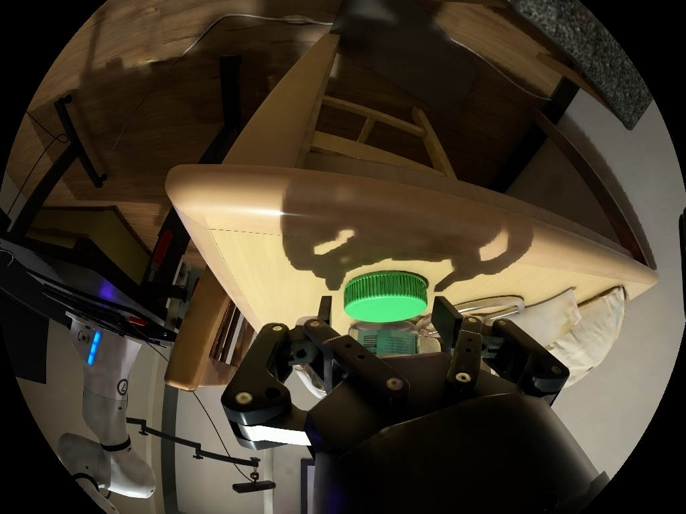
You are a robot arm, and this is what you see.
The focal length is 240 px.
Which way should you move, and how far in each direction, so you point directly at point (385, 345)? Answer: Right 1.1 cm; down 5.5 cm.
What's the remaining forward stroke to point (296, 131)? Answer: 1.0 cm.
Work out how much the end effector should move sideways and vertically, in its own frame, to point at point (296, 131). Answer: Left 6.1 cm; up 12.5 cm.
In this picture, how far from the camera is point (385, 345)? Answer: 21.0 cm.
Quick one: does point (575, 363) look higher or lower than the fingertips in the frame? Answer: Lower.
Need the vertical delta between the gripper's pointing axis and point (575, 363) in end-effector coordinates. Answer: Down 15.3 cm.
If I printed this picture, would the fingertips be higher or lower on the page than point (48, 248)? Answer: Lower.
